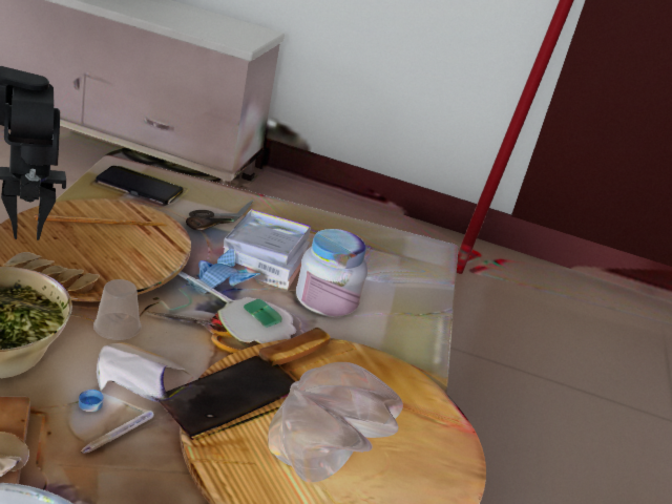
Checking pixel (466, 217) against the paper tissue @ (149, 385), the one with less depth is the paper tissue @ (149, 385).
Looking at the black handled scissors @ (207, 223) and the dark cleaver @ (271, 383), what sits nearer the lens is the dark cleaver.
Taking pixel (353, 263) as the reference, pixel (611, 93) is farther away by 4 feet.
